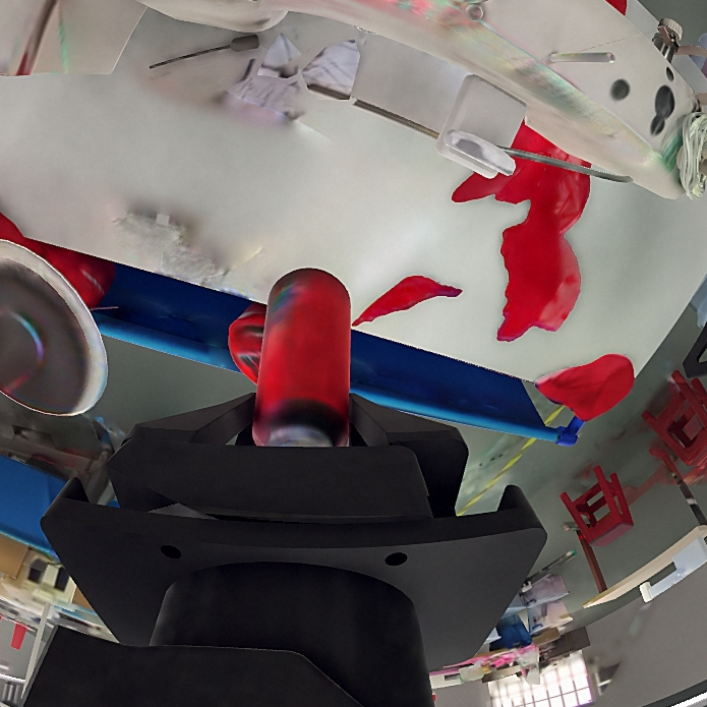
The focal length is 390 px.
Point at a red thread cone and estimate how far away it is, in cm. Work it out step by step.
Pixel: (299, 345)
Edge pixels: (260, 356), (349, 358)
Span in pixels = √((349 − 260)² + (358 − 356)²) = 89 px
True span ≈ 3.9 cm
Distance from the camera = focal length × true span / span in pixels = 390 × 3.9 / 89 = 17.1 cm
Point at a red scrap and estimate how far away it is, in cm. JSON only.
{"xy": [600, 375], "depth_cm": 53.4}
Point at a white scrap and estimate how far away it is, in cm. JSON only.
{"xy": [332, 76], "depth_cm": 31.1}
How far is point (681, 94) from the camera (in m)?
0.124
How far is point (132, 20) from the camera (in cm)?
21.0
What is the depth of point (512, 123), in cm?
20.7
